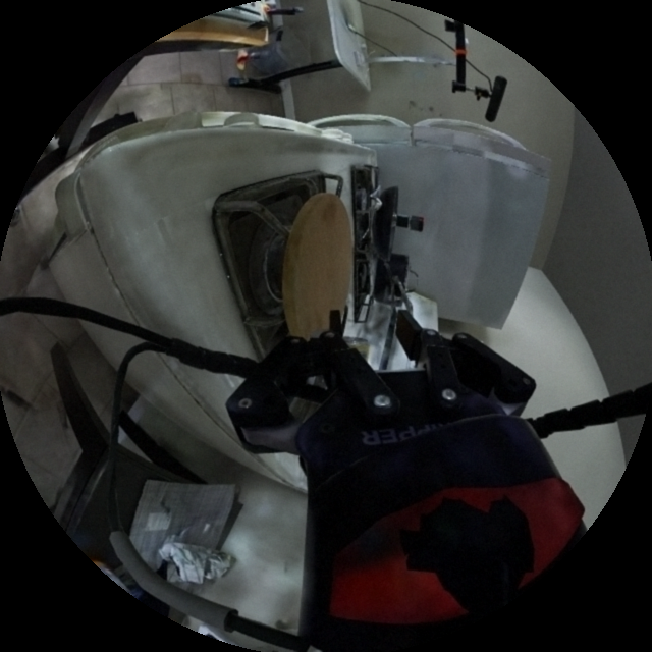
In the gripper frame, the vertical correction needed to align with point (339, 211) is 8.4 cm up.
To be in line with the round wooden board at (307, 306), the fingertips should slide 4.8 cm left.
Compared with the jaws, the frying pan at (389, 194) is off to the right.
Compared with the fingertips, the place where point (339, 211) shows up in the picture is higher.
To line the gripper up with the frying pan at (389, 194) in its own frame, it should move 11.8 cm right and 14.7 cm up.
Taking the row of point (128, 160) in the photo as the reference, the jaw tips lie below it.
